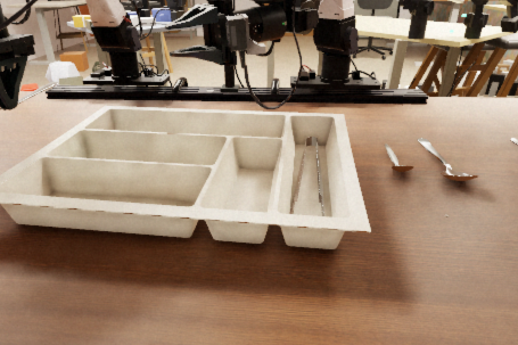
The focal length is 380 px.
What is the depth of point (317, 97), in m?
0.865
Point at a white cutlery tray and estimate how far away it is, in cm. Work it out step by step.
Pixel: (128, 177)
Edge pixels: (13, 166), (358, 182)
Span in the image = sqrt((358 - 13)^2 + (182 - 166)^2) = 345 px
Real span: about 43.1 cm
Distance = focal length * real span / span in the image = 380 * 43.1 / 345 = 47.5 cm
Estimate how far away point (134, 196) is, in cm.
50.7
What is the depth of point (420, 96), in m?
0.842
